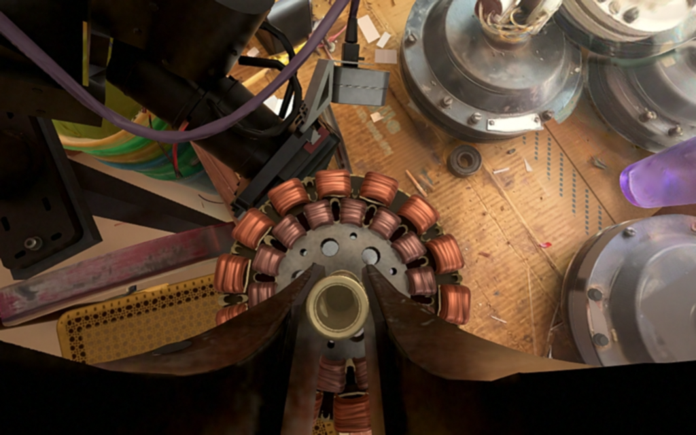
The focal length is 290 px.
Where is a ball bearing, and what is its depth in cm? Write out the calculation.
Pixel: (451, 162)
Edges: (452, 173), (476, 149)
Apparent span = sqrt((476 - 452)**2 + (173 - 149)**2) = 34 px
Physical span ~ 3.7 cm
Depth = focal length * physical span / apparent span = 290 * 3.7 / 34 = 31.6 cm
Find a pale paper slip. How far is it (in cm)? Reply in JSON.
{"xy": [367, 24], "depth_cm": 35.7}
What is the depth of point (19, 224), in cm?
28.1
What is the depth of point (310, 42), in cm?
14.4
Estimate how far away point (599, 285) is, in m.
0.258
